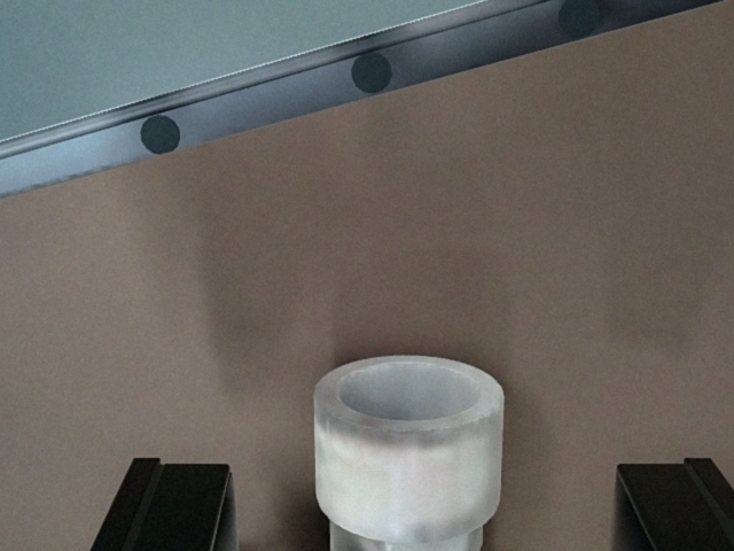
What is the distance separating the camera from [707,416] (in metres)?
0.195

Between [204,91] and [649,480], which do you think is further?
[204,91]

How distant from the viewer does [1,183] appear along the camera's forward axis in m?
0.180

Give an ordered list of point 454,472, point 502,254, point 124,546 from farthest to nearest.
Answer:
point 502,254
point 454,472
point 124,546

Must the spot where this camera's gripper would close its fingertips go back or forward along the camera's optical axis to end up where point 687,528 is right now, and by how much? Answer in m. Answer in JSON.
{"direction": "back", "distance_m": 0.029}

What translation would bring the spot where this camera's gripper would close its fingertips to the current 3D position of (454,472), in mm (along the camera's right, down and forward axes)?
(6, -4, -4)

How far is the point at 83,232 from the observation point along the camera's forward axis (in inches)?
7.13

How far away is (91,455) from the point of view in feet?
0.638

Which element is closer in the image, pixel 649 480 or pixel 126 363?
pixel 649 480

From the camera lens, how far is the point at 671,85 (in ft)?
0.576

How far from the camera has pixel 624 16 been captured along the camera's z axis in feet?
0.571

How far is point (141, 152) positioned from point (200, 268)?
0.024 meters

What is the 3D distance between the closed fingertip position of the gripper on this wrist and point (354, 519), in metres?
0.012

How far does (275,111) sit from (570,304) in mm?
66

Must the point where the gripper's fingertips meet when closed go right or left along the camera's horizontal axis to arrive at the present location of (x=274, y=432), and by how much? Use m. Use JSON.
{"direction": "left", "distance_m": 0.027}

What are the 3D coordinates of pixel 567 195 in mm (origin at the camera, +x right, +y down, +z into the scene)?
(37, -15, 181)

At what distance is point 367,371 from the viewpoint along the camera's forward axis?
18.3cm

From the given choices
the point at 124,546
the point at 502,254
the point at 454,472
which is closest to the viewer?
the point at 124,546

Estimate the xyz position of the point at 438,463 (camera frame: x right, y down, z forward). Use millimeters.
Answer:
(12, 31, 160)

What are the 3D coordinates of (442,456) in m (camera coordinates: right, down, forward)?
(0.012, 0.029, 0.159)

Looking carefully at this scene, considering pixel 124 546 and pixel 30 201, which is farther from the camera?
pixel 30 201

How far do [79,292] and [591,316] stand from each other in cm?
9.8

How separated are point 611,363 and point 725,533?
5.9cm

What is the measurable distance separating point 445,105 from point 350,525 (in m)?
0.076

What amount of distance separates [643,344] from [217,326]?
8.2 cm

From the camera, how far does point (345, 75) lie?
17.6 centimetres

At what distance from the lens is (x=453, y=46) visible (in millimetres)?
175
